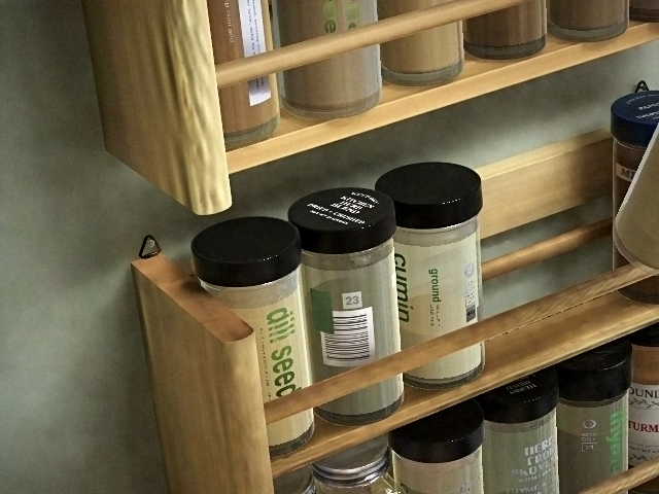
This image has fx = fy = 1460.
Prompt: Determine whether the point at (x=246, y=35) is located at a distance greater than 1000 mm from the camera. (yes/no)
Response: No.

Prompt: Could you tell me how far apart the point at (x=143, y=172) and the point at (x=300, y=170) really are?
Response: 113 mm.

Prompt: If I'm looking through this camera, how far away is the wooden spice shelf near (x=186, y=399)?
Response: 675 mm.

